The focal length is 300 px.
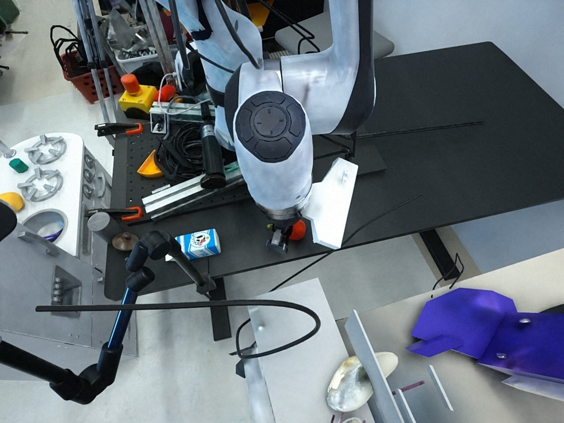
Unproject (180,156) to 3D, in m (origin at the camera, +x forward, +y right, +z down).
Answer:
(0.687, -0.234, -0.126)

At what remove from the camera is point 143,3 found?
0.700 meters

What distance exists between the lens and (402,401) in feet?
0.906

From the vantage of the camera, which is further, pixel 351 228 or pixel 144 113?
pixel 144 113

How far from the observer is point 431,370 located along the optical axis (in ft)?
0.946

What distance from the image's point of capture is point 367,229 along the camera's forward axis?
64.3 cm

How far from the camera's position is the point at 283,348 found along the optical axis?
0.298m

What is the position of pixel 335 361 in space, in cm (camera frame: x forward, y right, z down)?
(38.2, 6.9, 19.2)

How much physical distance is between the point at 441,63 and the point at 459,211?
552mm

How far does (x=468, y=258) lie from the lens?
1348mm

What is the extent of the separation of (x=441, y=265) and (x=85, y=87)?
2213 mm

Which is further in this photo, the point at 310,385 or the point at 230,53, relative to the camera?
the point at 230,53

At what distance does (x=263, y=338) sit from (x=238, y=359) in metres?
0.877

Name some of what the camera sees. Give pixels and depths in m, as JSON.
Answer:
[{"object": "brown round lid", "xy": [122, 239], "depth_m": 0.606}, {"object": "grey cylinder", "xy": [97, 221], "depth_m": 0.591}, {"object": "coiled black cable", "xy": [198, 168], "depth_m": 0.681}]

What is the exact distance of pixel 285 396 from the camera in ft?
1.190

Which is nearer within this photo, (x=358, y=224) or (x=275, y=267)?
(x=358, y=224)

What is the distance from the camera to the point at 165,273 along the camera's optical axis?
598 millimetres

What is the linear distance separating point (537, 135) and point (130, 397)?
61.02 inches
